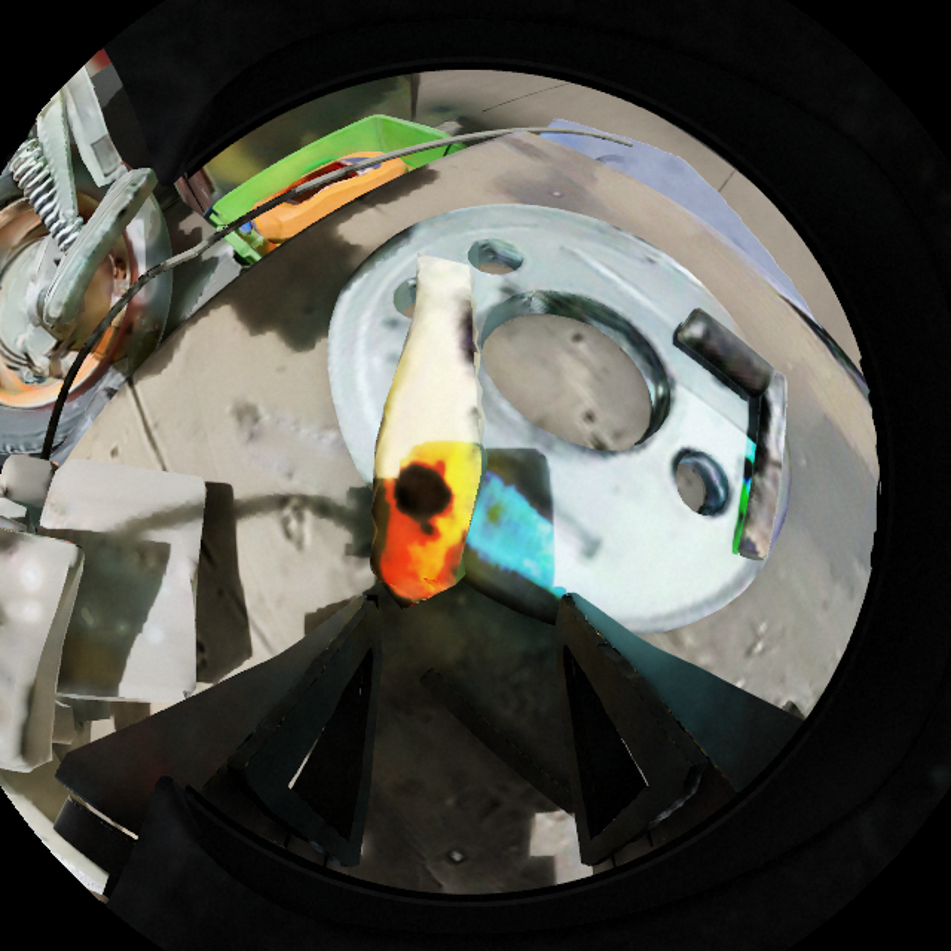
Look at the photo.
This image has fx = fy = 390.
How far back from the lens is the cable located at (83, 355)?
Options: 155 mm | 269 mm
155 mm
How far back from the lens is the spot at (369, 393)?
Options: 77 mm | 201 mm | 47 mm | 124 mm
124 mm
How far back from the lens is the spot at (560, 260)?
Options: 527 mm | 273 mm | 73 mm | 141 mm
141 mm
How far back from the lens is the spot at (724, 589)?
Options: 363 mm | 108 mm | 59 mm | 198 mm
108 mm
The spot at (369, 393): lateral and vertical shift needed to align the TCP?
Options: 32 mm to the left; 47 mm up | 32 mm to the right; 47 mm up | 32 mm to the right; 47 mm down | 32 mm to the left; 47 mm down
32 mm to the left; 47 mm up
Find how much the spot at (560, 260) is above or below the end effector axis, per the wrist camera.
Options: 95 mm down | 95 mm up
95 mm up
